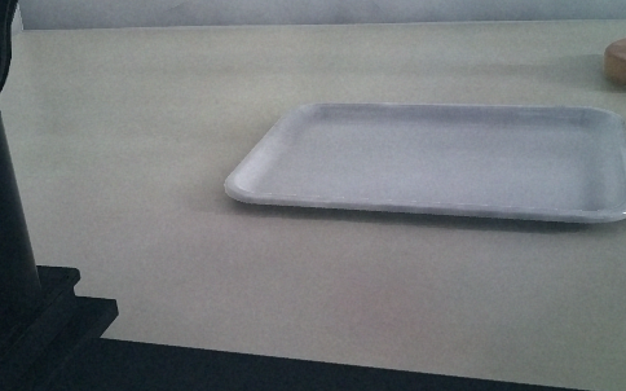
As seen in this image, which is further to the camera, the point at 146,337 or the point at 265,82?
the point at 265,82

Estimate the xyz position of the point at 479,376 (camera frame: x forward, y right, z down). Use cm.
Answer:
(36.1, 7.3, 7.9)

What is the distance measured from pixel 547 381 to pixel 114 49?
29.76 inches

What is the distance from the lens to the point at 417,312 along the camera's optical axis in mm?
409

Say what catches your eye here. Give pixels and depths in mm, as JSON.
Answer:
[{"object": "white tray", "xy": [317, 171], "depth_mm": 577}]

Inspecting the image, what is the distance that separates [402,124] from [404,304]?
0.263 meters

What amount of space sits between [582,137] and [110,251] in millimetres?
349

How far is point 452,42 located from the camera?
2.931 feet

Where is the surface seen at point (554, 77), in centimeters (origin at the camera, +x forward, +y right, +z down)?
(75.1, 22.1, -10.9)

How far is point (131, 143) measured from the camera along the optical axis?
666 millimetres

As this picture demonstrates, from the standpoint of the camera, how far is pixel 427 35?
3.045ft

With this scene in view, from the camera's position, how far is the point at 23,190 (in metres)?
0.587

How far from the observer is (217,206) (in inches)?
21.26

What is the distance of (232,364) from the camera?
32.9 centimetres

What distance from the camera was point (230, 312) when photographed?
16.52 inches

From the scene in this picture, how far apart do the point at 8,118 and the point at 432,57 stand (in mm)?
428

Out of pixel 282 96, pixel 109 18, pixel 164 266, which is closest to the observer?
pixel 164 266

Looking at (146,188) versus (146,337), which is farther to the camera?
(146,188)
